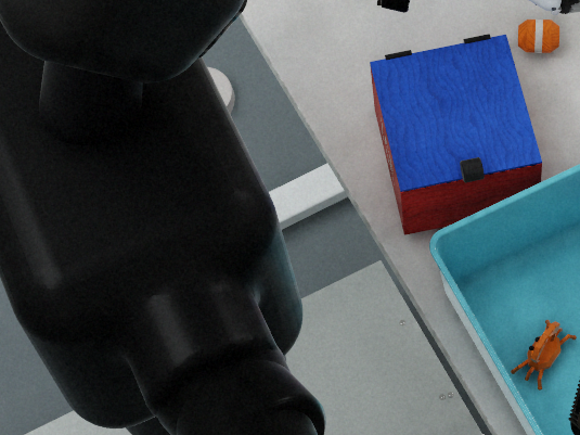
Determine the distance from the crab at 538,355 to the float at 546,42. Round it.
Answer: 1 foot
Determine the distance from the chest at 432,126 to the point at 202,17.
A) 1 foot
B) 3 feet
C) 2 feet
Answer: C
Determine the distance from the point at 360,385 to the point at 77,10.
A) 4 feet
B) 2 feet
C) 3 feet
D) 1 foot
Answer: A
